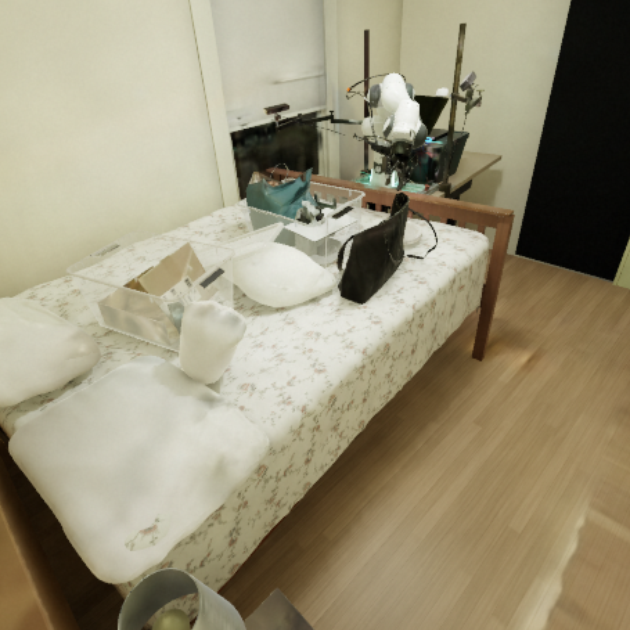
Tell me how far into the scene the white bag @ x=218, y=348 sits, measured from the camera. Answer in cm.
126 cm
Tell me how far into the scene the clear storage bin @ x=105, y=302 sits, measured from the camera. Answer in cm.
160 cm
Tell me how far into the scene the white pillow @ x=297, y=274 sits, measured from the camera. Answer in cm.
174 cm
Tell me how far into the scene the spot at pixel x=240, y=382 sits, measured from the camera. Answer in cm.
140 cm
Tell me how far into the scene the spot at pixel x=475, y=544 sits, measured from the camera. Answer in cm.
174 cm
